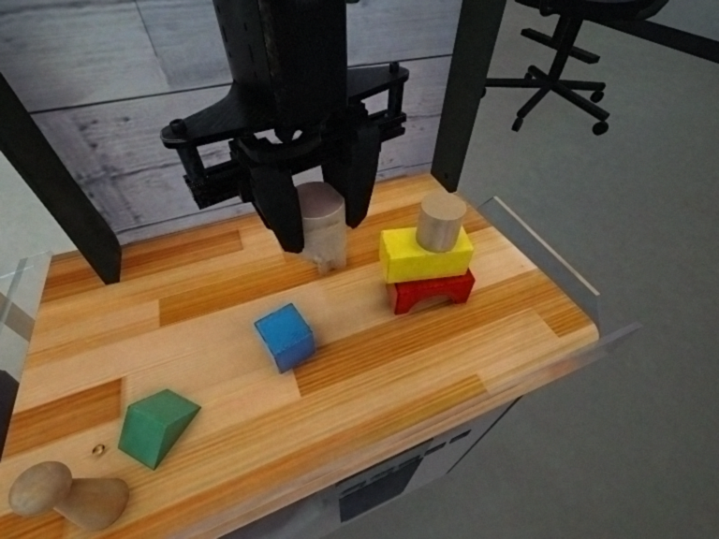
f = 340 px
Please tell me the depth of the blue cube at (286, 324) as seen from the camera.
0.230m
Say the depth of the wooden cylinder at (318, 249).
0.171m
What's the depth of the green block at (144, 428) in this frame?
0.199m
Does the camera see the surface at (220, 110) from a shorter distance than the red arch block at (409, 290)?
yes
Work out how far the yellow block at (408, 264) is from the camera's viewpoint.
0.237m
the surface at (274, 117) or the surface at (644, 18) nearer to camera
the surface at (274, 117)
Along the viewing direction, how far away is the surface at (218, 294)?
0.281m
